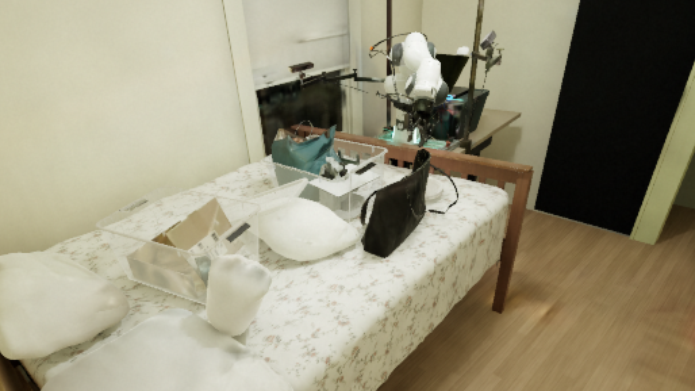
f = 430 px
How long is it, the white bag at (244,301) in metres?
Roughly 0.25 meters
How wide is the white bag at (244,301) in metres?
Roughly 0.18 meters
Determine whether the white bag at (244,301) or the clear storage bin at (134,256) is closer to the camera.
The white bag
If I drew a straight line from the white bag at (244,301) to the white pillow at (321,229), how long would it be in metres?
Roughly 0.58 meters
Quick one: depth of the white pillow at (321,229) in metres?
Roughly 1.74 meters
